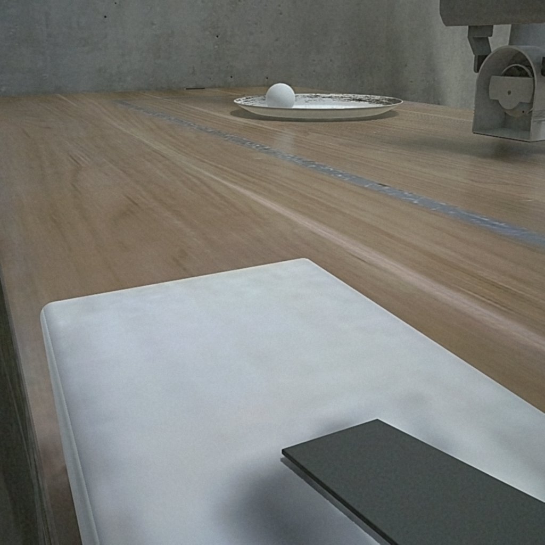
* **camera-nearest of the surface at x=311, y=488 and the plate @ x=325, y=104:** the surface at x=311, y=488
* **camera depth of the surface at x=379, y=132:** 754 millimeters
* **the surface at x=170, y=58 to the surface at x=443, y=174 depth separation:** 918 millimeters
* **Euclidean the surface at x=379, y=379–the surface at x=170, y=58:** 1442 millimeters
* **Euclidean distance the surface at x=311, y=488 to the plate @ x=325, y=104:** 1028 millimeters
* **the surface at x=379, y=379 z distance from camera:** 109 millimeters
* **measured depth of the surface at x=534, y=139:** 594 millimeters
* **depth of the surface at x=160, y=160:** 580 millimeters
